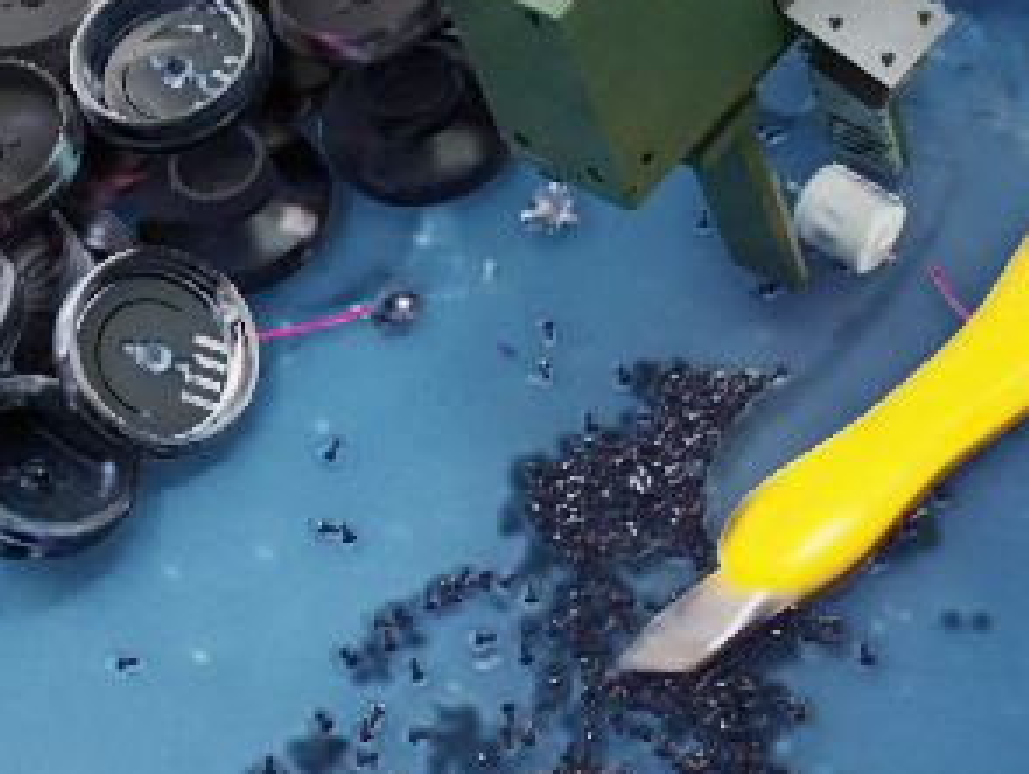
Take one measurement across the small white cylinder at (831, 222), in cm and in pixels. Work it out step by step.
True size: about 2.4 cm
Edges: (817, 248), (859, 175)
Apparent size = sqrt((859 - 817)^2 + (248 - 175)^2) = 84 px
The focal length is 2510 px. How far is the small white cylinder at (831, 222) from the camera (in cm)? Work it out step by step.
Depth = focal length * true size / apparent size = 2510 * 2.4 / 84 = 71.7 cm
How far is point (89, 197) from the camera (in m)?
0.778
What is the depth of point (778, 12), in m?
0.635
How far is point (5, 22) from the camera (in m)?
0.795
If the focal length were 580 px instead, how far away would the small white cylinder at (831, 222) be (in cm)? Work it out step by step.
Depth = focal length * true size / apparent size = 580 * 2.4 / 84 = 16.6 cm
